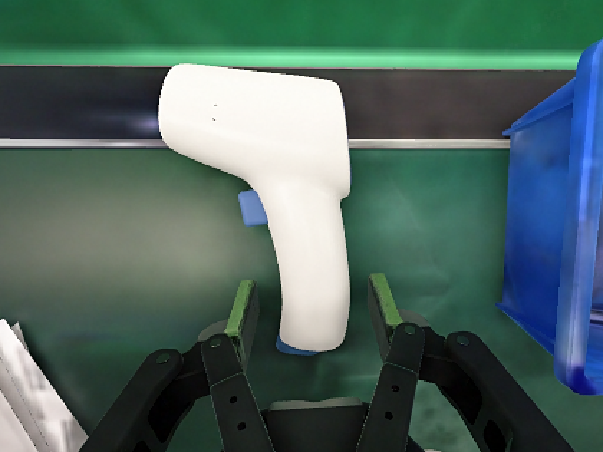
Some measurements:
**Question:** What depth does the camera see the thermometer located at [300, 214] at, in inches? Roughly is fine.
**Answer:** 5 in or so.

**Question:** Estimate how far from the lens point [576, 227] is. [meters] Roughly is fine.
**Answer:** Close to 0.10 m.

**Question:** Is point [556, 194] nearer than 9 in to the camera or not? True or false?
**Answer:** True

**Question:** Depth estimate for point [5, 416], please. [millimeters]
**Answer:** I'd estimate 162 mm.

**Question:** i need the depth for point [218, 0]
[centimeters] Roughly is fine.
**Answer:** It's about 19 cm away.

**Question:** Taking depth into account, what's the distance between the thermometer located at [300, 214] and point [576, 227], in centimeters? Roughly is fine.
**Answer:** Just about 11 cm.

